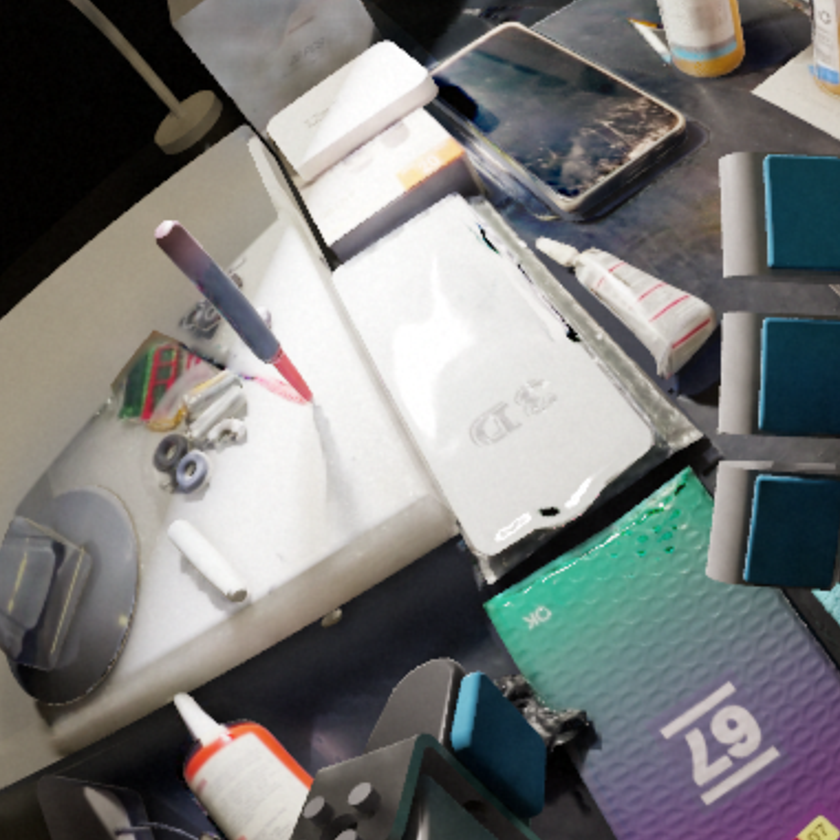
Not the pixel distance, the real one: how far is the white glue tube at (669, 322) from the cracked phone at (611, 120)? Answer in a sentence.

The white glue tube at (669, 322) and the cracked phone at (611, 120) are 0.131 metres apart.

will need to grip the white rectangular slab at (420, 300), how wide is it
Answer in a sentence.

Side to side, the width of the white rectangular slab at (420, 300) is about 0.075 metres.

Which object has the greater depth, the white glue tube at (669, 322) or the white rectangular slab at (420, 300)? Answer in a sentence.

Between the white glue tube at (669, 322) and the white rectangular slab at (420, 300), the one lying at greater depth is the white rectangular slab.

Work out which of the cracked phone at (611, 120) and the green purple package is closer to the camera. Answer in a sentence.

Of the cracked phone at (611, 120) and the green purple package, the lower depth value goes to the green purple package.

